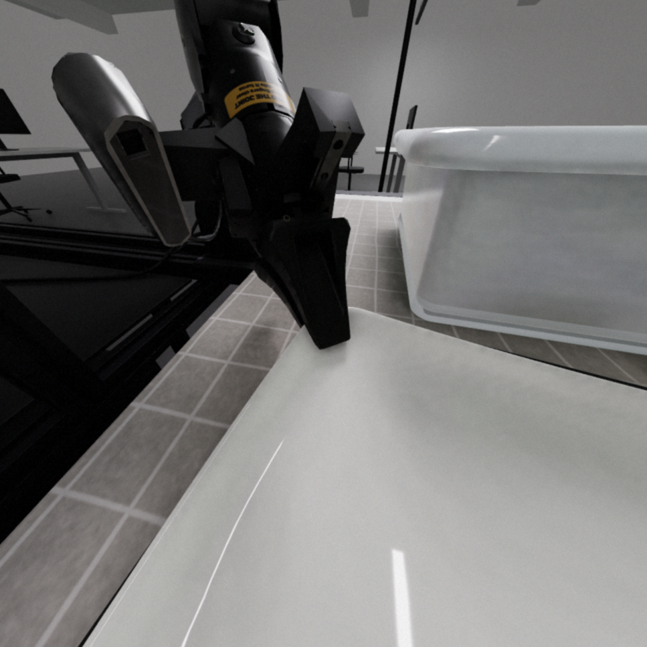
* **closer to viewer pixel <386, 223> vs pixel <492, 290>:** pixel <492, 290>
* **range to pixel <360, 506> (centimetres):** 9.1
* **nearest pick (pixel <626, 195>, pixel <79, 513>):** pixel <79, 513>
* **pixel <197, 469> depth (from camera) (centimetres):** 12.1
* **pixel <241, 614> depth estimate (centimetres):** 7.1
